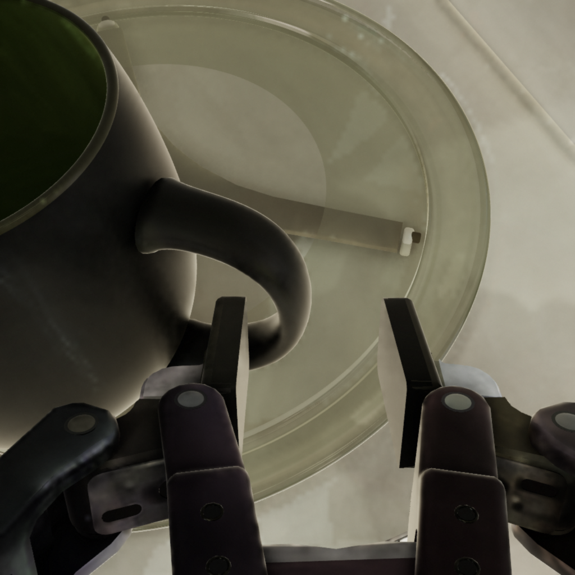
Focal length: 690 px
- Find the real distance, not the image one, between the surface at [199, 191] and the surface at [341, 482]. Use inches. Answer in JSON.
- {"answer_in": 4.2}
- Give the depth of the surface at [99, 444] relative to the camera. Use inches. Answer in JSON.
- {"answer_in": 4.5}
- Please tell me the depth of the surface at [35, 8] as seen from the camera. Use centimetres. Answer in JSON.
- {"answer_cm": 17.6}
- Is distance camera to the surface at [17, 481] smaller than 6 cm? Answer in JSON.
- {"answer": false}
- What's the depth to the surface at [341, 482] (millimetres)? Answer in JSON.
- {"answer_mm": 218}
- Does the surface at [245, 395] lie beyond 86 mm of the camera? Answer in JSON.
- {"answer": true}
